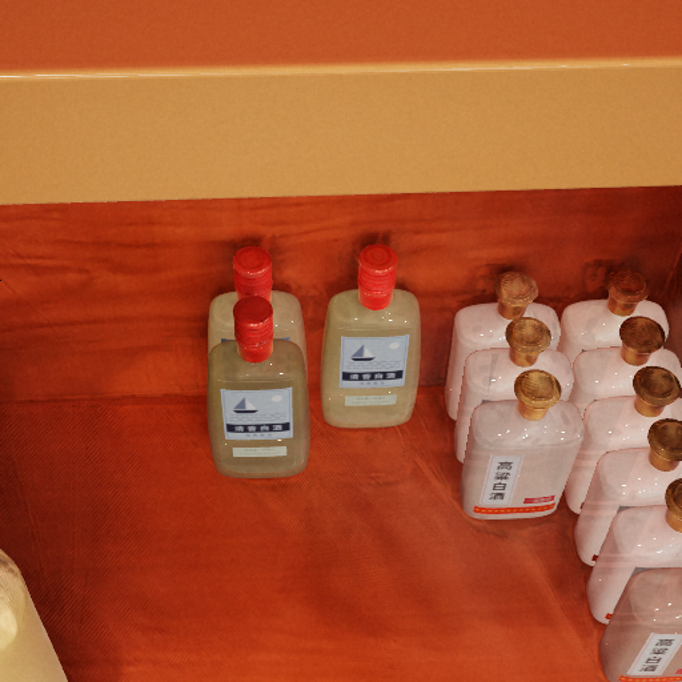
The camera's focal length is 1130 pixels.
Could you estimate how far the spot at (301, 147) is from the camera? Roughly is fine. Tell me briefly. Answer: Depth: 0.26 m.
Depth estimate for the red capped glass bottle located at (241, 408), please. Roughly is fine. Tell me briefly. Answer: It's 0.68 m away.
Quick one: depth of the spot at (133, 39)? Roughly is fine. Tell me briefly. Answer: Close to 0.25 m.
